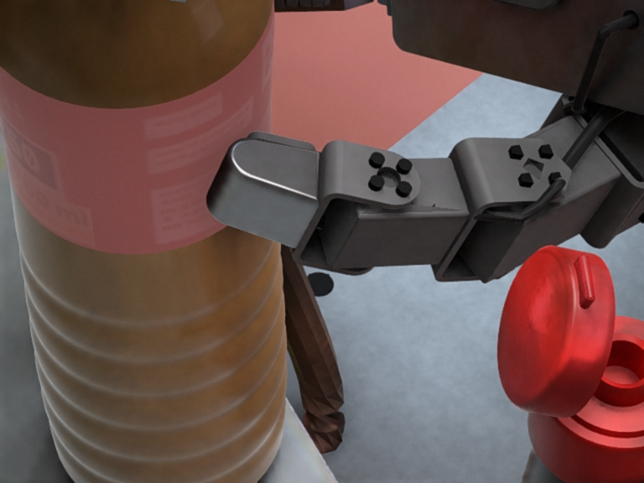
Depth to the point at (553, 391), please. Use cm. About 39.4 cm.
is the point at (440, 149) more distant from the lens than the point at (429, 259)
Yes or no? yes
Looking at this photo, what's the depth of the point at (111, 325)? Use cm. Somewhere near 62.2 cm.
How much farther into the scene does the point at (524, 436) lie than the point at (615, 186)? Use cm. The point at (524, 436) is farther by 31.8 cm.
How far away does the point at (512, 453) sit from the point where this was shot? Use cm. The depth is 91.7 cm.
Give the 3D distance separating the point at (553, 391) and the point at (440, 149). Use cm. Approximately 62.0 cm.
